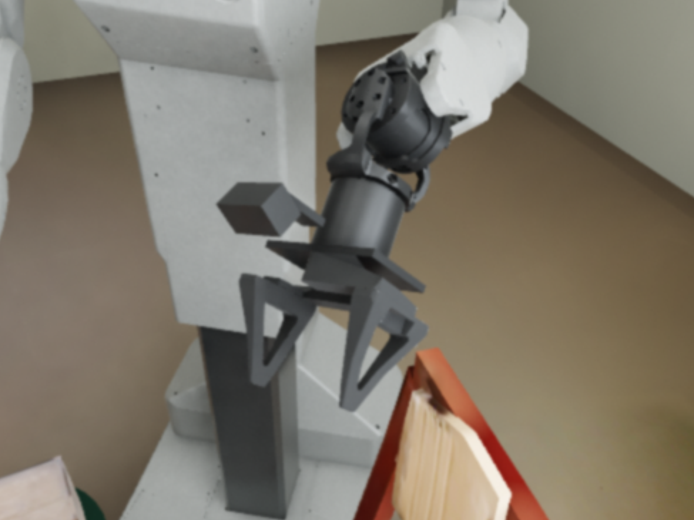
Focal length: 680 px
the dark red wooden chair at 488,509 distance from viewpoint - 0.46 m.
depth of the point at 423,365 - 0.54 m.
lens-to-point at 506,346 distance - 2.06 m.
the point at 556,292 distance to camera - 2.28 m.
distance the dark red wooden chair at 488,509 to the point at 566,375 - 1.63 m.
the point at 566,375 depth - 1.97 m.
